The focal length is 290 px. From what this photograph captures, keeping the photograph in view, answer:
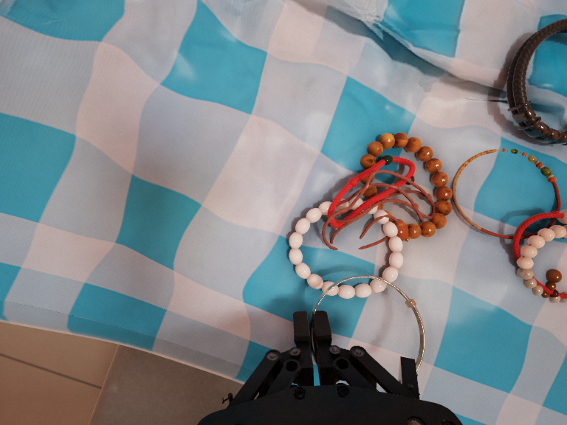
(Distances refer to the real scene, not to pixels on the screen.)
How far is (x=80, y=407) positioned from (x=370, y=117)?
2.952 feet

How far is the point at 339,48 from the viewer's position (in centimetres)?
18.9

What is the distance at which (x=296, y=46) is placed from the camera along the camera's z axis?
184 mm

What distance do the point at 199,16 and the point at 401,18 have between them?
0.125 metres

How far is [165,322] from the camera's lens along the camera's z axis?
0.578 ft

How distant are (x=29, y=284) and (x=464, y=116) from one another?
287 mm

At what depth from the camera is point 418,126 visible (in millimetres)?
204

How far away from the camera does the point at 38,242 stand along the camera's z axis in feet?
0.529

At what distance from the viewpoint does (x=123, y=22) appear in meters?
0.167

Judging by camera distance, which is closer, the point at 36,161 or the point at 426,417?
the point at 426,417

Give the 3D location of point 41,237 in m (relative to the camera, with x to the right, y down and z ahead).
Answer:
(-0.135, 0.014, 0.162)

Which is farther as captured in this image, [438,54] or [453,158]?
[453,158]

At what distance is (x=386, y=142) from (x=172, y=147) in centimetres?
13.6

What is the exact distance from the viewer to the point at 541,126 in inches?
7.10

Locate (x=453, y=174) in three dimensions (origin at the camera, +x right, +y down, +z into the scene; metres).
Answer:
(0.117, -0.026, 0.200)

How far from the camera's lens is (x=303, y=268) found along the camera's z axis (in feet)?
0.575

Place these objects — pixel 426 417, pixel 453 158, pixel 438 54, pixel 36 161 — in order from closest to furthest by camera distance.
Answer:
pixel 426 417
pixel 36 161
pixel 438 54
pixel 453 158
